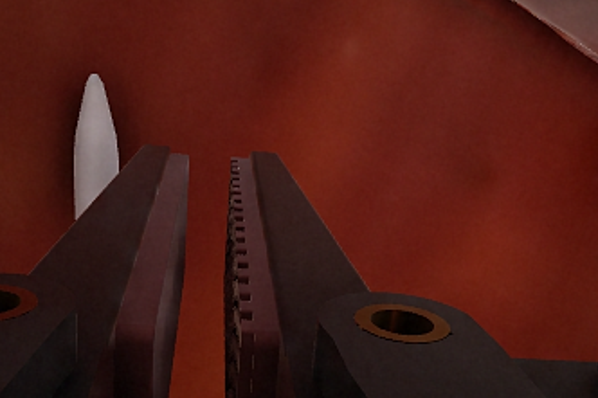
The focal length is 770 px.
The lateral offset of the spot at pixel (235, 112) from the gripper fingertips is 0.6 cm to the right.
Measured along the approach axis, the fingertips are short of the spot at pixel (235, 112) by 7.0 cm.
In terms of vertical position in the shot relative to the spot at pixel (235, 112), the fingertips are further down.
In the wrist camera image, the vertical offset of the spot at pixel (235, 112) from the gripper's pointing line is 0.8 cm up.
